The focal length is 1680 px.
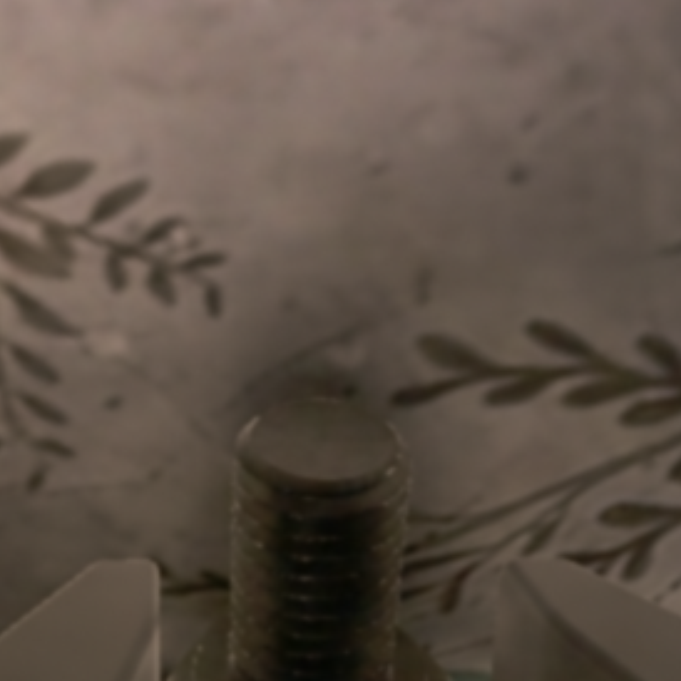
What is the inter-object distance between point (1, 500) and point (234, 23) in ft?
0.166

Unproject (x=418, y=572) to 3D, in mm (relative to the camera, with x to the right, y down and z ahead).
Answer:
(7, 22, 156)

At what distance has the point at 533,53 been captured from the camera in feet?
0.398

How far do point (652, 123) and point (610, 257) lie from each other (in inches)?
0.48

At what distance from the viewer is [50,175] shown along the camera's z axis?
124 millimetres

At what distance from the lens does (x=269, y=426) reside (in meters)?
0.134

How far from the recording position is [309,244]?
13.0cm

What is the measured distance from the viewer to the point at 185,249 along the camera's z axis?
0.426 ft

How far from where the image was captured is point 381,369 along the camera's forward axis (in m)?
0.139

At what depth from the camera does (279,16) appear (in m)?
0.118

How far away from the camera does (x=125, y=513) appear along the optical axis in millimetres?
148

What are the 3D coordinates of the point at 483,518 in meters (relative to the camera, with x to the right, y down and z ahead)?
(0.013, 0.016, 0.151)

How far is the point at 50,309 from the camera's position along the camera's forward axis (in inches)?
5.21

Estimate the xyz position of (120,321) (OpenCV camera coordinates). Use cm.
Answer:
(-1.8, -0.1, 13.4)
